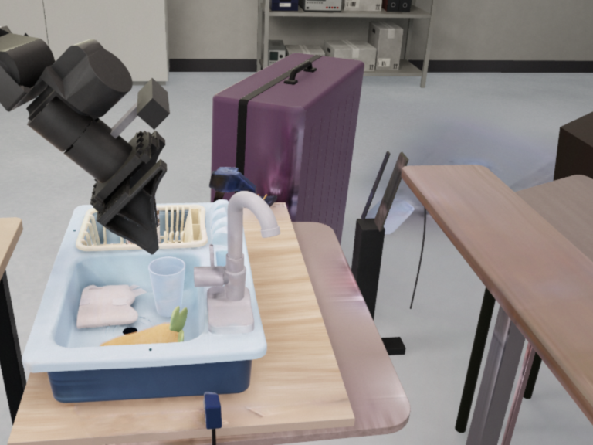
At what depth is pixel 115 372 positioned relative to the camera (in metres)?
0.717

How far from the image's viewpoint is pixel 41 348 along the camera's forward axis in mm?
692

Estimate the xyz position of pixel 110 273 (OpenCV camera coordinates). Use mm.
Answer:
(-265, 73, 894)

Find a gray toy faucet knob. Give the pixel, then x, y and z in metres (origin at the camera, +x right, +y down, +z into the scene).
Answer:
(210, 274), at (-0.103, 0.062, 0.756)

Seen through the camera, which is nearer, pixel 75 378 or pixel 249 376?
pixel 75 378

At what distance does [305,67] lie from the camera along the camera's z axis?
1.927 meters

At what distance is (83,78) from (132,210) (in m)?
0.162

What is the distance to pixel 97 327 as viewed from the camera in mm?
820

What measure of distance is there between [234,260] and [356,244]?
3.537ft

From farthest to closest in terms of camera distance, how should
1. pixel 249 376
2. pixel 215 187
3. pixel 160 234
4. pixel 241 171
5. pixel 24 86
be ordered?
pixel 241 171, pixel 215 187, pixel 160 234, pixel 249 376, pixel 24 86

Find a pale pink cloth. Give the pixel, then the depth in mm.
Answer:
(110,303), 845 mm

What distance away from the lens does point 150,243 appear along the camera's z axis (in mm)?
758

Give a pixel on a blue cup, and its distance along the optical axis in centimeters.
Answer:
[163,273], 85.4 centimeters

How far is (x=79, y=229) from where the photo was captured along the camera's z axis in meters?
0.940

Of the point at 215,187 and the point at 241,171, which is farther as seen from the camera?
the point at 241,171

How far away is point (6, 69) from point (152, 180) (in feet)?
0.626

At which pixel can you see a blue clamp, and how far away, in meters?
[225, 178], 1.192 meters

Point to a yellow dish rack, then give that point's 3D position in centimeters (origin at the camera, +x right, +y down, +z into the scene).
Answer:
[198, 234], at (-15.1, 1.8, 97.0)

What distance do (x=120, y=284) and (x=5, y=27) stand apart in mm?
375

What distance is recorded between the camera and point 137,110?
689 mm

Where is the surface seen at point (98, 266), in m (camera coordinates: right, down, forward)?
(-0.281, 0.063, 0.888)

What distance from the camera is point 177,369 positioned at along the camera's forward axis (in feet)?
2.388

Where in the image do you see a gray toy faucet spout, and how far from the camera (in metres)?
[233, 253], 0.748 metres
